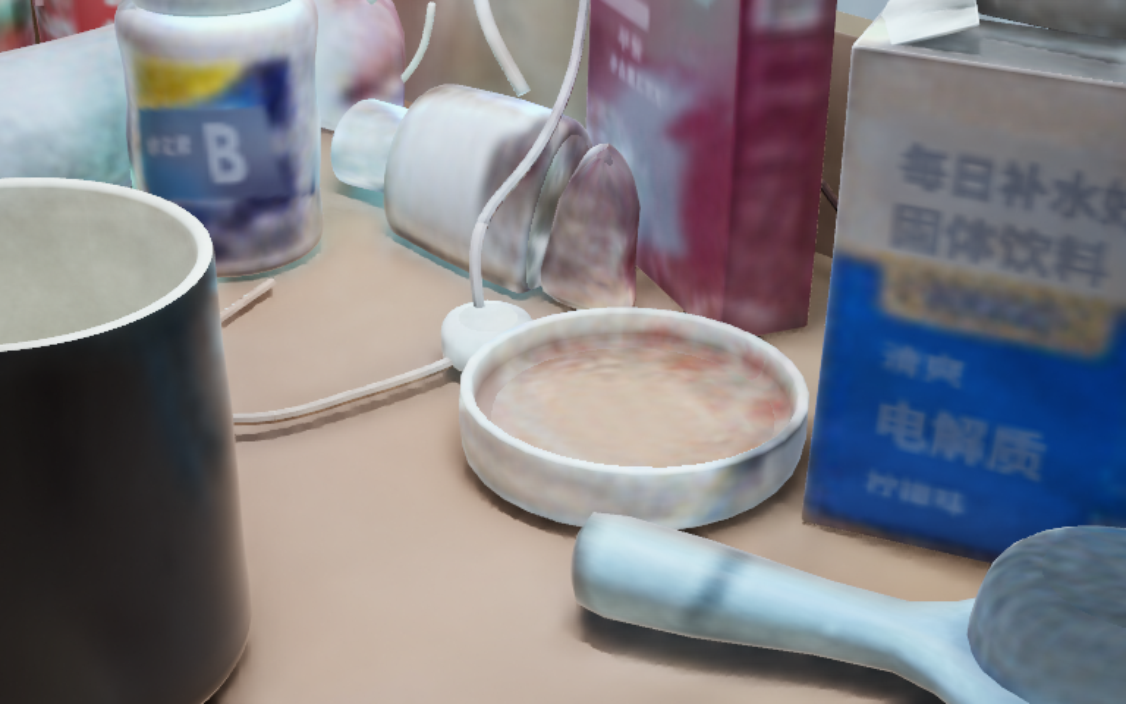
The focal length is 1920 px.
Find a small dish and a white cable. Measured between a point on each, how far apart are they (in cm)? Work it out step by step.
Small dish: pixel (701, 451), depth ≈ 50.9 cm
White cable: pixel (466, 319), depth ≈ 56.2 cm
Difference in the image plane ≈ 7.4 cm
Depth difference = 56.2 - 50.9 = 5.3 cm
Straight-line distance = √(difference in the image plane² + depth difference²) = √(7.4² + 5.3²) = 9.1 cm
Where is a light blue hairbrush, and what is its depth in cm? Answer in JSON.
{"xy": [1003, 635], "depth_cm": 41.0}
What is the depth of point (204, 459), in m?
0.41
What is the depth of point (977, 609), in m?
0.42
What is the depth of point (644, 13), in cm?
59.3
